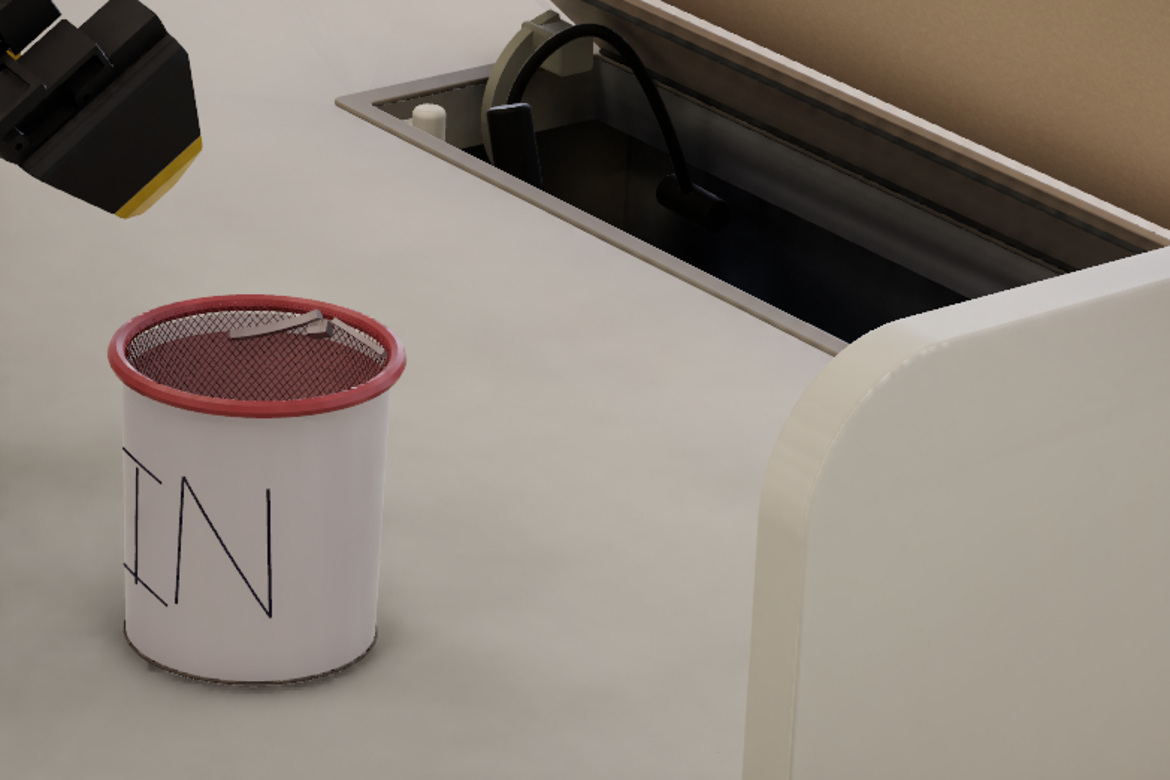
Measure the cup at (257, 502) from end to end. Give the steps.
True size ≈ 12.8 cm
Opposite edges: (257, 294), (257, 685)
Size in pixels = 685 - 294 = 391 px
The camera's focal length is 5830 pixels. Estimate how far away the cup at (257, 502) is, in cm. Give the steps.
Distance from the camera = focal length × true size / size in pixels = 5830 × 12.8 / 391 = 190.9 cm
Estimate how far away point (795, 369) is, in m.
2.073
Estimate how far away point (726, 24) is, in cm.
244.9
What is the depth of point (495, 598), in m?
1.880
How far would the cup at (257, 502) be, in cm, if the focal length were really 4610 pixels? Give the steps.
Distance from the camera = focal length × true size / size in pixels = 4610 × 12.8 / 391 = 150.9 cm
